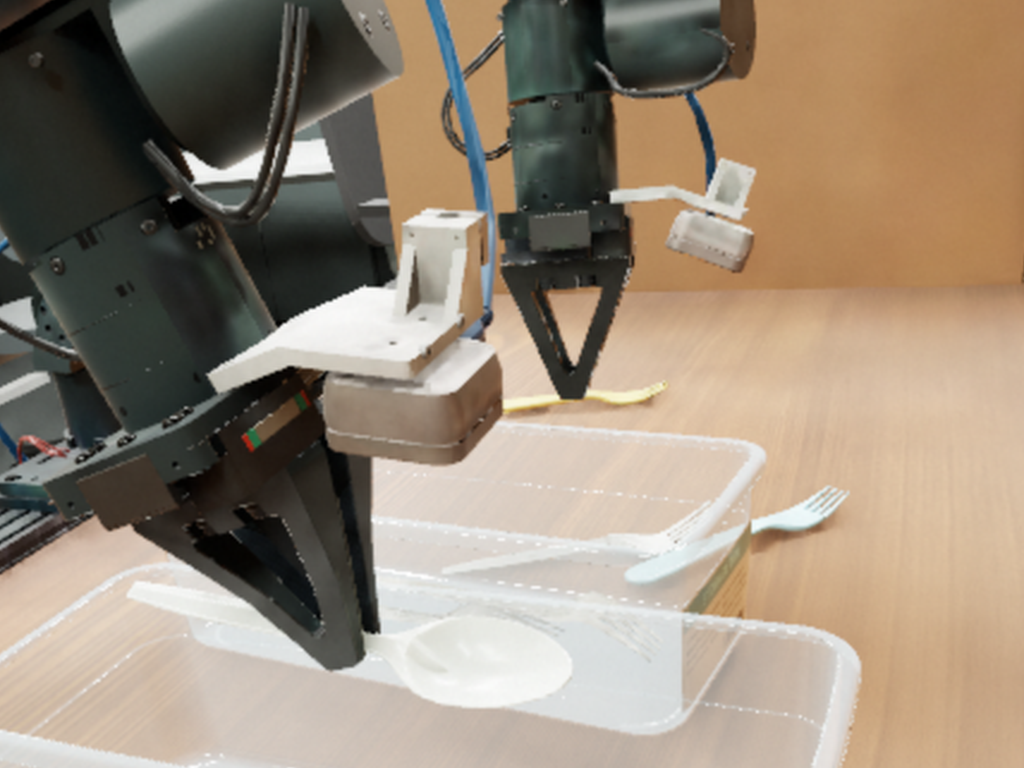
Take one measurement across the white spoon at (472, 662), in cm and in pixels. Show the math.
True size ≈ 6.1 cm
Edges: (387, 662), (571, 662)
Apparent size = 571 - 387 = 184 px
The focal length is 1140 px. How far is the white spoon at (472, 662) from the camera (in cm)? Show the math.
Depth = focal length × true size / apparent size = 1140 × 6.1 / 184 = 37.8 cm
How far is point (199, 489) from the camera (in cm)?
31.7
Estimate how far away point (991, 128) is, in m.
1.056
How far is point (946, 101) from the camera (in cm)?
106.2
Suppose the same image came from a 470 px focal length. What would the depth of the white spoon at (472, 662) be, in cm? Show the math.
Depth = focal length × true size / apparent size = 470 × 6.1 / 184 = 15.6 cm
